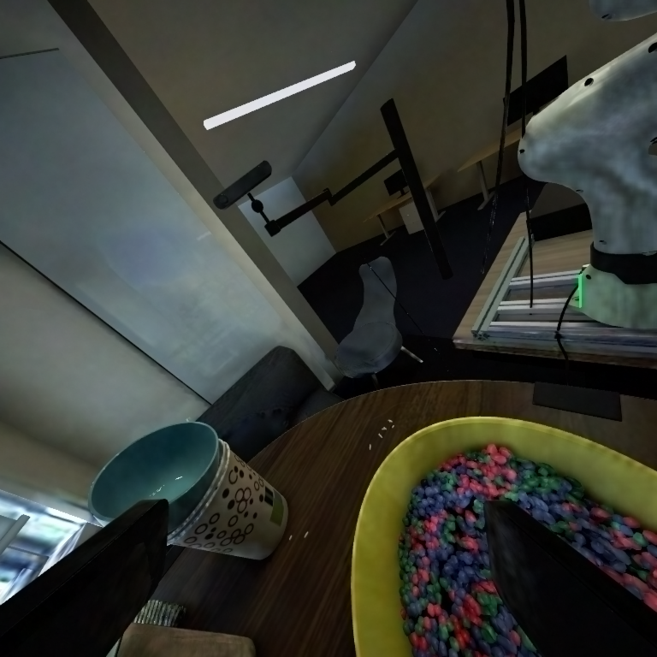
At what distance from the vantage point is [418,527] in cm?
15.1

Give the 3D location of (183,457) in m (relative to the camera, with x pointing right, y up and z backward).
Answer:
(-0.161, -0.143, -0.231)

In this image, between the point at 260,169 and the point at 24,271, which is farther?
the point at 24,271

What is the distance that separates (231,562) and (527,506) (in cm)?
31.2

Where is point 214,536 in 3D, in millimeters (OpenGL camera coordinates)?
(-103, -187, -187)

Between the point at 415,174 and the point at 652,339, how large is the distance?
27.98 inches

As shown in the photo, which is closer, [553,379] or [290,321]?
[553,379]

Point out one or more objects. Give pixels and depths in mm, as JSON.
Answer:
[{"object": "yellow bowl", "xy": [377, 565], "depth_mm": 140}, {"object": "white patterned cup", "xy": [233, 520], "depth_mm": 196}, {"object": "chair", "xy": [356, 351], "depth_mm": 1485}, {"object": "gravel", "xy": [487, 485], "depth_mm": 148}, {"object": "paper cup", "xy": [205, 499], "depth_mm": 180}]

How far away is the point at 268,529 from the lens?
22.2cm

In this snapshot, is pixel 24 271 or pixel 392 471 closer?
pixel 392 471

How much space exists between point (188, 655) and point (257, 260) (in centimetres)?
170.2

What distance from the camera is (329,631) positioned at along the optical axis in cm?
16.3

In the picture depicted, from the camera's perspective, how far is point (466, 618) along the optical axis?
12.0cm

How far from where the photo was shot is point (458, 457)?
16.7cm

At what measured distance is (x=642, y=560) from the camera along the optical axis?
103 mm

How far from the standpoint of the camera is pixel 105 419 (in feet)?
3.93

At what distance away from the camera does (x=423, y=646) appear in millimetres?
117

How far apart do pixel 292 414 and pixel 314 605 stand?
1.41 meters
